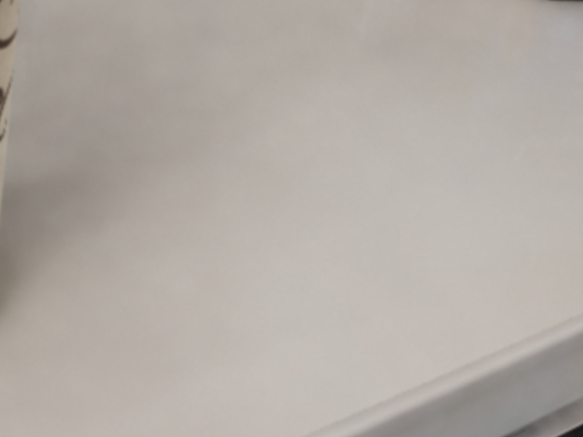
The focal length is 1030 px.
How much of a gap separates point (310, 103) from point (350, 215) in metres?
0.063

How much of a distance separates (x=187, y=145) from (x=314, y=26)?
0.103 m

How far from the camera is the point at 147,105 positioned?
0.353 metres

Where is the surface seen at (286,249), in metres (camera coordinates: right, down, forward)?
(-0.002, 0.009, 0.303)

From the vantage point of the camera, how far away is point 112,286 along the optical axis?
281 mm

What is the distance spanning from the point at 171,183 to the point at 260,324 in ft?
0.214

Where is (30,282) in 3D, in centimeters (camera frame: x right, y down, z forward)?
(-7.1, 1.8, 27.8)

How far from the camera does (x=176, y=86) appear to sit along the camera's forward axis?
1.199 feet

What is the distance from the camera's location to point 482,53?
1.361ft

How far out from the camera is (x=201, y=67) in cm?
37.8

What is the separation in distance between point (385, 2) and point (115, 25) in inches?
4.68

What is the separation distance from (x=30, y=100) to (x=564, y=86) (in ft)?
0.666

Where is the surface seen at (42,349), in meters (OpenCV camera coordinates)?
(-0.063, 0.033, 0.260)

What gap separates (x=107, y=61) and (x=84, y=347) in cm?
14.3

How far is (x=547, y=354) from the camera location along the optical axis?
11.48 inches

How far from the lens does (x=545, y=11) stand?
1.485 feet

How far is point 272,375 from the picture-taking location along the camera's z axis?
0.264 metres

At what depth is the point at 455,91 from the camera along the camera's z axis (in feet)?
1.274
